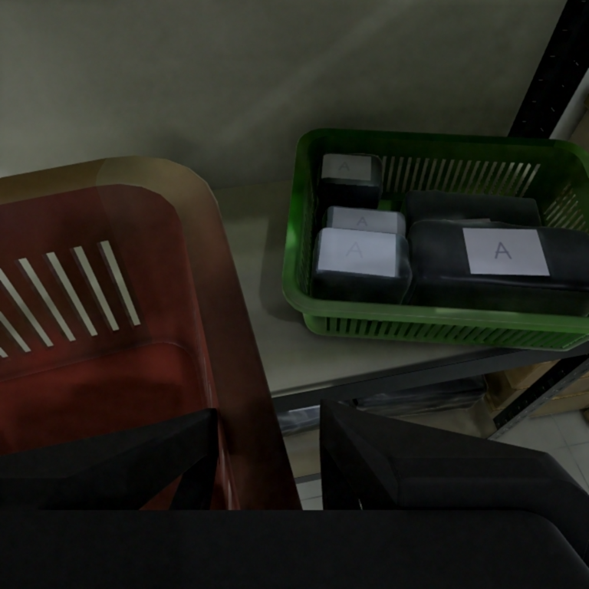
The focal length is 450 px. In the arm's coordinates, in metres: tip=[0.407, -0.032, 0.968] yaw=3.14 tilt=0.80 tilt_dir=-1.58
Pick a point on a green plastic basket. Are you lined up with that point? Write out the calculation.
Green plastic basket: pixel (457, 330)
Going straight down, the gripper lands at: (290, 564)
Gap right in the picture ≈ 0.168 m
Gap up in the picture ≈ 0.174 m
Picture right, in the arm's axes = (cos(yaw), sin(yaw)) = (cos(3.14), sin(3.14)) = (-1.000, 0.002)
Picture up, in the arm's axes = (-sin(yaw), cos(yaw)) = (-0.002, -1.000)
Move = gap right × picture right + gap up × picture up = 0.168 × (-1.000, 0.002) + 0.174 × (-0.002, -1.000) = (-0.168, -0.174) m
Target = tip + move = (0.407, -0.032) + (-0.168, -0.174) = (0.239, -0.206) m
Distance to move = √((-0.168)² + (-0.174)²) = 0.242 m
Lined up (within 0.02 m)? 0.242 ≥ 0.02, so no
